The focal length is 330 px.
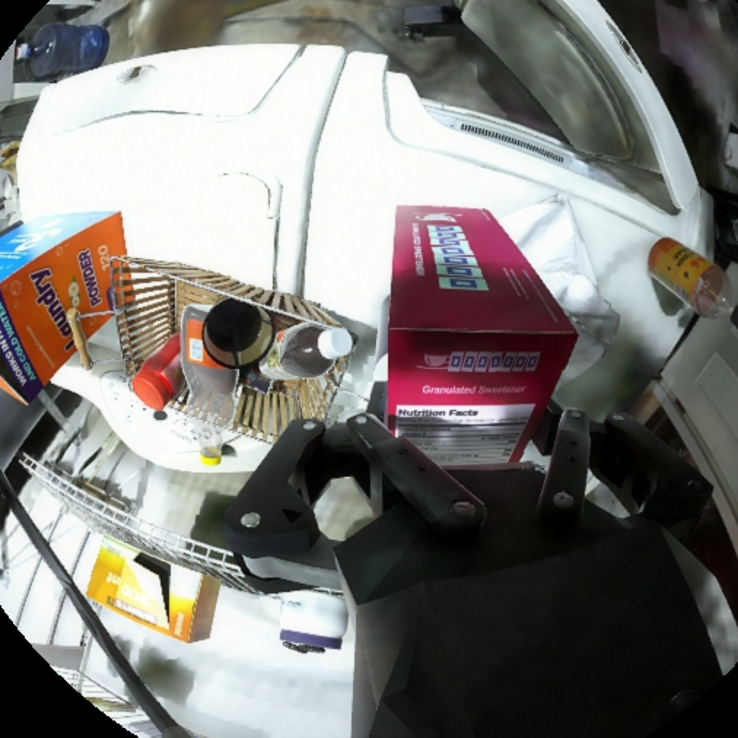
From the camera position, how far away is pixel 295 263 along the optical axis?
1.366 ft

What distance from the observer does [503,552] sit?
2.44 inches

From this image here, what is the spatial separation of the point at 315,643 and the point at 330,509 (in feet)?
1.517

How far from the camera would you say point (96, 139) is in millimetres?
290

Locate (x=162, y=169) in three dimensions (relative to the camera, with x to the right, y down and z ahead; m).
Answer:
(-0.289, -0.258, 0.328)

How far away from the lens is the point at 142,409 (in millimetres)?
524

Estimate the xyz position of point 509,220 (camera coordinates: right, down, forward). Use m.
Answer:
(0.155, -0.161, 0.313)

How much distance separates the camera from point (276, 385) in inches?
21.48

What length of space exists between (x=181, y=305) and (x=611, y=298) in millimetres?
661

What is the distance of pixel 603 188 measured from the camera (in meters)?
0.332

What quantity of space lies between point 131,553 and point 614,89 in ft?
3.295

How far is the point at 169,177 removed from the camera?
33.6 cm

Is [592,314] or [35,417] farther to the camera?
[35,417]

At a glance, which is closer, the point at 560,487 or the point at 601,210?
the point at 560,487

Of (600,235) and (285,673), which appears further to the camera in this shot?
(285,673)

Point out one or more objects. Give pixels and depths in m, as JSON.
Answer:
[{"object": "wooden slat basket", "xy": [194, 290], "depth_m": 0.430}, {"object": "white appliance", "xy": [247, 73], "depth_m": 0.283}, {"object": "open dryer door", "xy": [543, 18], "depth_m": 0.218}, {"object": "pink box", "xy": [461, 302], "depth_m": 0.111}, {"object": "orange box", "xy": [190, 607], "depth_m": 0.352}]

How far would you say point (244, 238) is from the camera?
0.378 meters

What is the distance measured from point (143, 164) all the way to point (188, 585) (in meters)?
0.609
